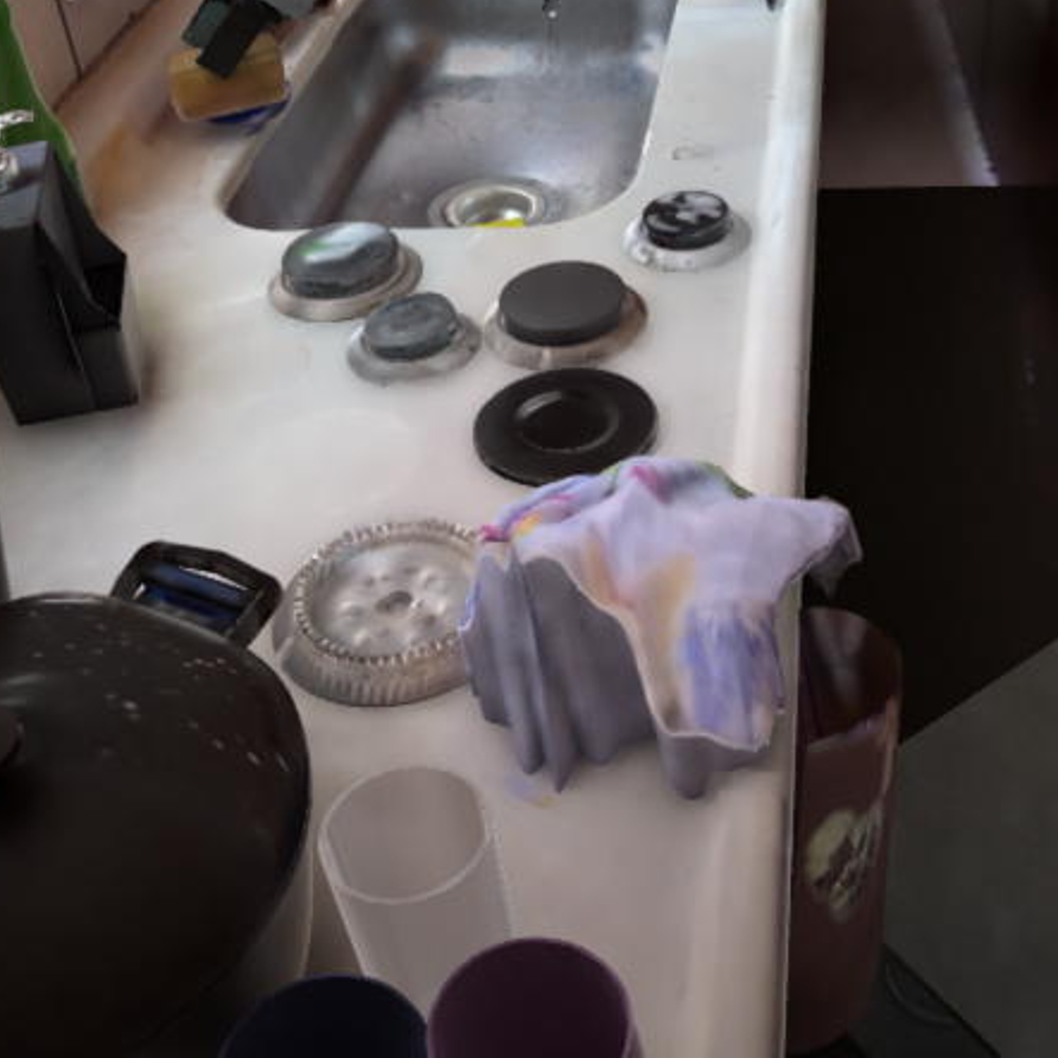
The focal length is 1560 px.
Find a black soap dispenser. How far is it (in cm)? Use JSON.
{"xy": [53, 364], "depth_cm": 97.2}
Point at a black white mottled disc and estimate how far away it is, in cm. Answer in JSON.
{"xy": [700, 230], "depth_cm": 105.9}
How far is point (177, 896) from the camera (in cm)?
54.4
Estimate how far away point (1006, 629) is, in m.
1.882
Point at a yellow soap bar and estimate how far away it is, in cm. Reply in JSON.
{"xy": [240, 94], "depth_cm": 129.0}
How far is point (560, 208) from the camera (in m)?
1.449
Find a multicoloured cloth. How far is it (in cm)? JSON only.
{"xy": [693, 660], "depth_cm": 68.6}
